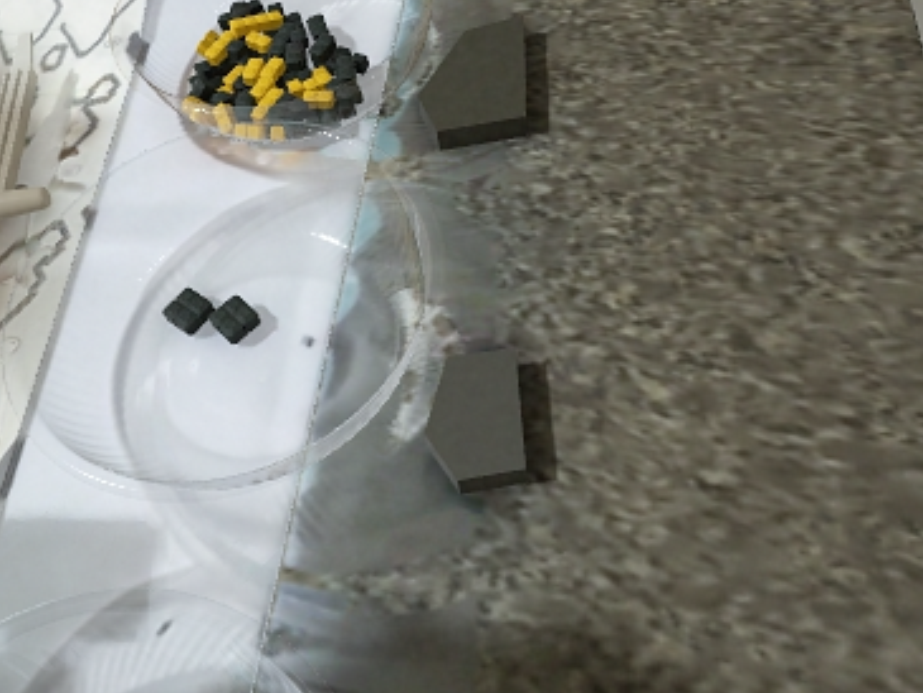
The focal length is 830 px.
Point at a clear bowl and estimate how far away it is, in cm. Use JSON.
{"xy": [125, 398], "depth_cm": 33.6}
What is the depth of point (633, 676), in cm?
26.2
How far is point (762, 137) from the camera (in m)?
0.381
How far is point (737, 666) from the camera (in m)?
0.260
